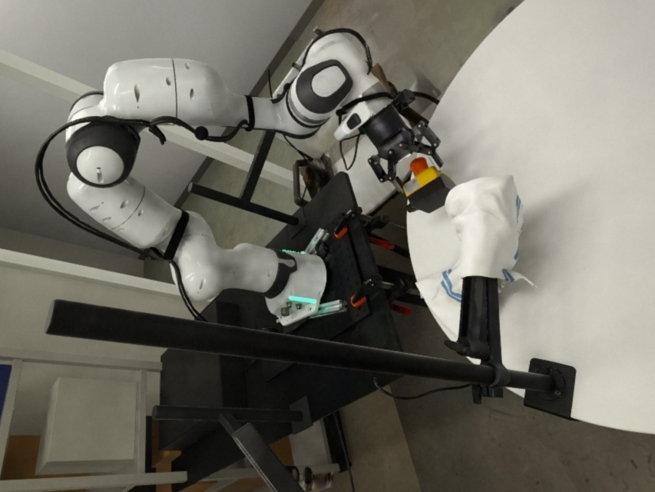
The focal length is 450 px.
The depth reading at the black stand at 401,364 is 546 mm.
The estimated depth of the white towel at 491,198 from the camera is 694 mm.
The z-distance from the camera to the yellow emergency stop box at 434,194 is 899 mm.
